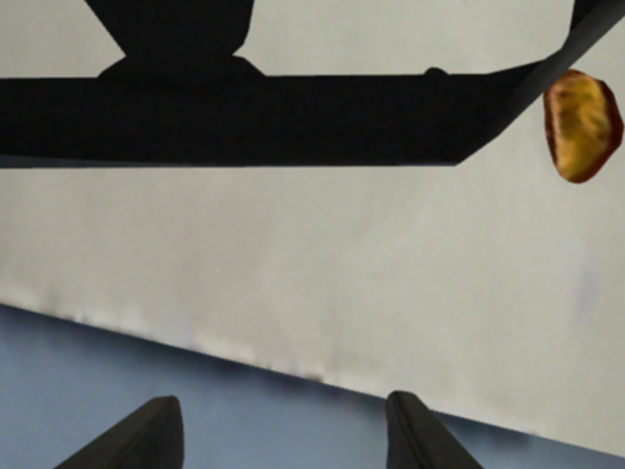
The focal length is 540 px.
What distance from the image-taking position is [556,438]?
150 millimetres

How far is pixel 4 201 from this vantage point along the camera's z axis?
174 millimetres

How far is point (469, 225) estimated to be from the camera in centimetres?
16.5

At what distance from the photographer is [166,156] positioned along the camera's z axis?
0.02 metres

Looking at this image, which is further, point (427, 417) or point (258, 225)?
point (258, 225)

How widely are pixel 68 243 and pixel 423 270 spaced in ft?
0.36

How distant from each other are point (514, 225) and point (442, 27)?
0.230 feet

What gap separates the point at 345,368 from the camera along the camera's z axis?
6.19 inches

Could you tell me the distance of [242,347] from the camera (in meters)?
0.16

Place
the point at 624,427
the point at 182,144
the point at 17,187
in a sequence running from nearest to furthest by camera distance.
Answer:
the point at 182,144 < the point at 624,427 < the point at 17,187

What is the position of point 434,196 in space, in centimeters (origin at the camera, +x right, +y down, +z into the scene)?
(3.8, -1.2, 16.8)

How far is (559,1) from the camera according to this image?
181 mm

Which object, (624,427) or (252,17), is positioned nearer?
(624,427)

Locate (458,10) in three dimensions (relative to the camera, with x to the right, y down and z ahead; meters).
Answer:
(0.049, -0.074, 0.182)

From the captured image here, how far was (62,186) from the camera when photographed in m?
0.17

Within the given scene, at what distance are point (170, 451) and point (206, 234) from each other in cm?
8.3

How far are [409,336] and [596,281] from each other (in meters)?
0.06
